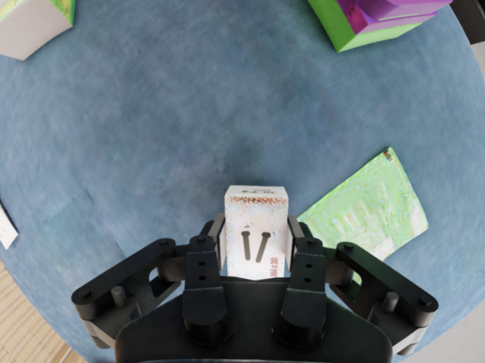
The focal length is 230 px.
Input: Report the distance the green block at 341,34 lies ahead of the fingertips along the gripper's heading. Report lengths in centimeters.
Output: 1.3 centimeters
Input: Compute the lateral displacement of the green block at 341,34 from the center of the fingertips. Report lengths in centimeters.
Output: Right: 5.8 centimeters
